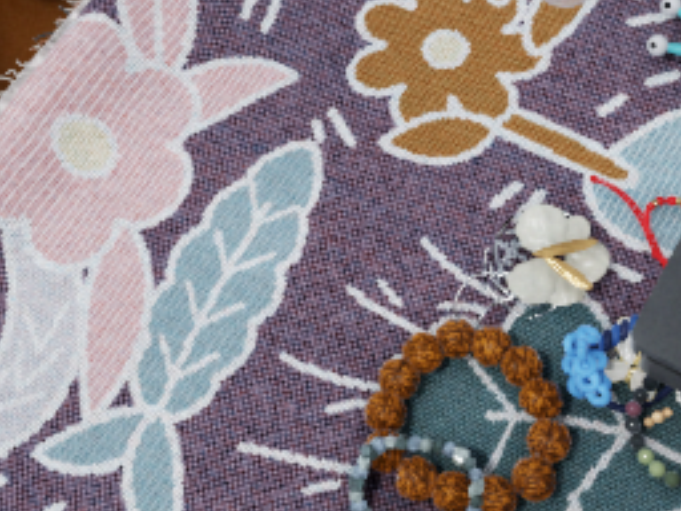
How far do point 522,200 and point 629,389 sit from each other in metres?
0.116

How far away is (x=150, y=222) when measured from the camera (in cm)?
72.6

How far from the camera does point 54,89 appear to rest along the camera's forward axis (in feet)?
2.400

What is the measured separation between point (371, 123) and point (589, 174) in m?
0.124

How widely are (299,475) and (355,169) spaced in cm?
17.4

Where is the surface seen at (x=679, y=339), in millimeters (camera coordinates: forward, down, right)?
(519, 31, 131)

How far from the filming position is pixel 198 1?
772mm

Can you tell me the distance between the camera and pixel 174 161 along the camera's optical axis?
743 millimetres

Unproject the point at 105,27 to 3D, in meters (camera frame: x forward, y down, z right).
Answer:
(0.748, -0.135, -0.140)

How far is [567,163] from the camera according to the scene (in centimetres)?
71.6

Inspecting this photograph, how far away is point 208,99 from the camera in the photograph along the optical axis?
2.490ft

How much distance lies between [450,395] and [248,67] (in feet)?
0.771

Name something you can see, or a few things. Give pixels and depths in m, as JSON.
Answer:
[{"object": "brown bead bracelet", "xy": [387, 411], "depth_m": 0.645}]

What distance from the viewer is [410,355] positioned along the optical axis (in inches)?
25.97

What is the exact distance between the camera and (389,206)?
2.346 feet
